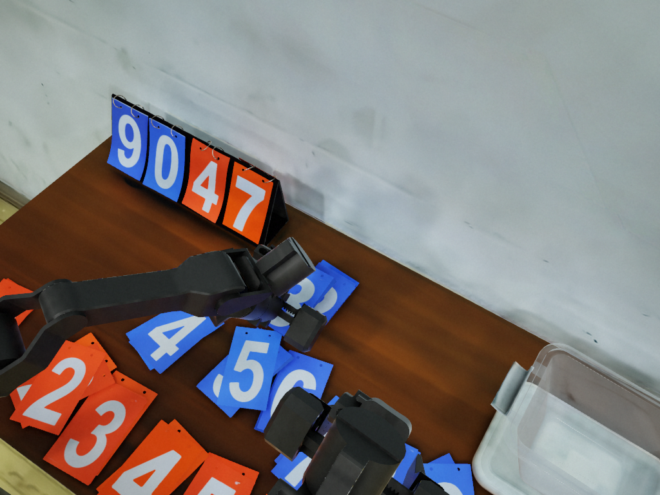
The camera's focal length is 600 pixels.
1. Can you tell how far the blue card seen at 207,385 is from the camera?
Close to 36.9 in.
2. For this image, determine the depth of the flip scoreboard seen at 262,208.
I'd estimate 41.1 in.
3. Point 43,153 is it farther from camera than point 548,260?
yes
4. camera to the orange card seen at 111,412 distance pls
Estimated at 35.5 in.
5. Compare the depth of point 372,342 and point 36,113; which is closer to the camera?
Going with point 372,342.
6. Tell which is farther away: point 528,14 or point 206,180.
The more distant is point 206,180.
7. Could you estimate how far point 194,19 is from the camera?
That's 39.1 in.
